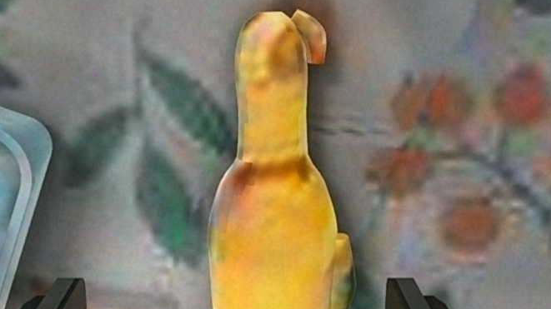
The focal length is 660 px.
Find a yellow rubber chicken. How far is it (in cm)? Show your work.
Location: (288, 255)
Edges: (210, 215), (332, 205)
Apparent size = sqrt((332 - 210)^2 + (215 - 205)^2) = 122 px
Physical size: about 3.9 cm
Depth = focal length * physical size / apparent size = 660 * 3.9 / 122 = 21.1 cm
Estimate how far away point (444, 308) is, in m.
0.17
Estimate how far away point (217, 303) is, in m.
0.21
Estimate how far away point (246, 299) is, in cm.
20.0
